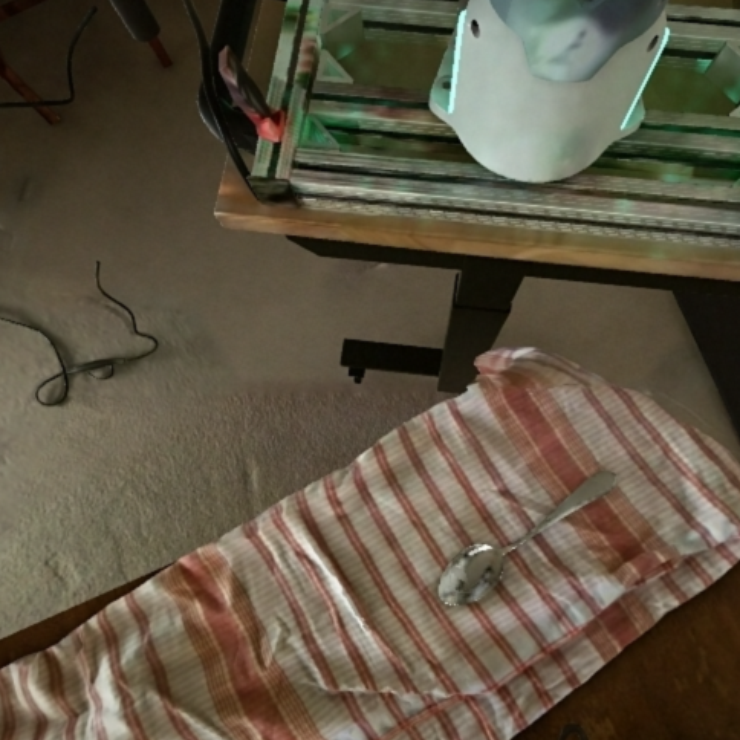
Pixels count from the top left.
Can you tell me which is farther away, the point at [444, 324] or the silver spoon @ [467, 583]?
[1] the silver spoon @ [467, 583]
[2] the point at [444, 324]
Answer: [2] the point at [444, 324]
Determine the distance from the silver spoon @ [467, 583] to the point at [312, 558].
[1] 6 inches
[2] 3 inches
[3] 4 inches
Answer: [1] 6 inches
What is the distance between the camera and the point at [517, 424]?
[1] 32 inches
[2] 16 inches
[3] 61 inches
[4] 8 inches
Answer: [2] 16 inches
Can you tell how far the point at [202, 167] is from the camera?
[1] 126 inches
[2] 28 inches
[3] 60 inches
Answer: [3] 60 inches
